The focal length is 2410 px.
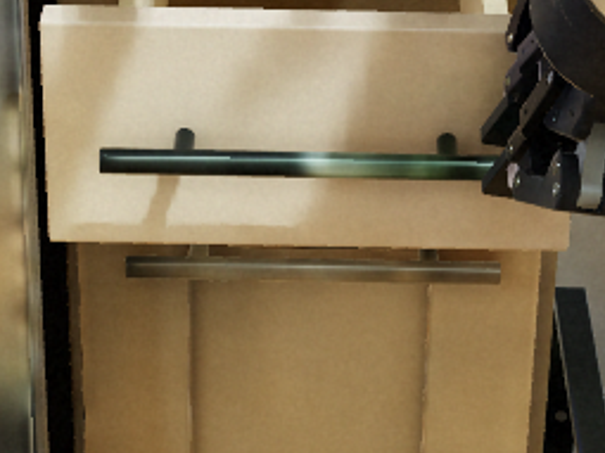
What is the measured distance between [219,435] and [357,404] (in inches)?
3.06

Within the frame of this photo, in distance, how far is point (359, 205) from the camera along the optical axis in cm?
110.7

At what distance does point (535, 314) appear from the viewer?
1269mm

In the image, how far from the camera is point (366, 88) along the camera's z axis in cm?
107.8

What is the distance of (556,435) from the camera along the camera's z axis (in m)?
1.959

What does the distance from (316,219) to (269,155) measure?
0.058 m

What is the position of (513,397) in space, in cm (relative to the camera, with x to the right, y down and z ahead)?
(11.3, 9.2, 129.4)

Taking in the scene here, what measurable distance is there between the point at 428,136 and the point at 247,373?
0.839 feet

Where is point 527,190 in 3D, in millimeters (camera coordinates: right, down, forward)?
(93, -15, 994)

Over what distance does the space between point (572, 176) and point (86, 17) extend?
240 mm

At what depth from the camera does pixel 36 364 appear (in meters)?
1.206

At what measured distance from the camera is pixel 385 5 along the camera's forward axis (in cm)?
131.1

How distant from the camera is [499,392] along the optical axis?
1293mm

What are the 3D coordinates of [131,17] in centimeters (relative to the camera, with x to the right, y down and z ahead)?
(-7.5, -9.2, 106.9)

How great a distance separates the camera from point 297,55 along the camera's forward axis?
1.071m

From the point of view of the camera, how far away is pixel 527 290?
4.139 feet

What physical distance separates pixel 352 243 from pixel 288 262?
112mm
